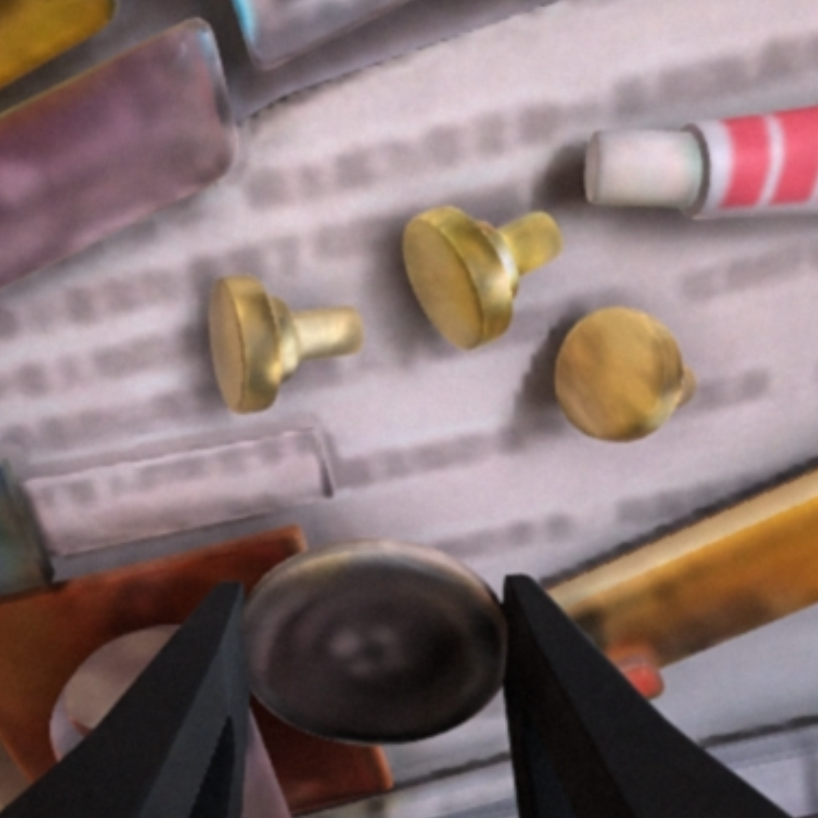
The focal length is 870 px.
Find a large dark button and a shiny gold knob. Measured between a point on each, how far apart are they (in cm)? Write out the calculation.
Large dark button: at (341, 658), depth ~ 10.5 cm
Shiny gold knob: at (463, 267), depth ~ 9.9 cm
Offset in the image plane ~ 4.9 cm
Depth offset = 10.5 - 9.9 = 0.6 cm
Distance = sqrt(offset in the image plane**2 + depth offset**2) = sqrt(4.9**2 + 0.6**2) = 4.9 cm
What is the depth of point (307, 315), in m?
0.112
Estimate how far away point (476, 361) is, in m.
0.126
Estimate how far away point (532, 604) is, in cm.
9.4
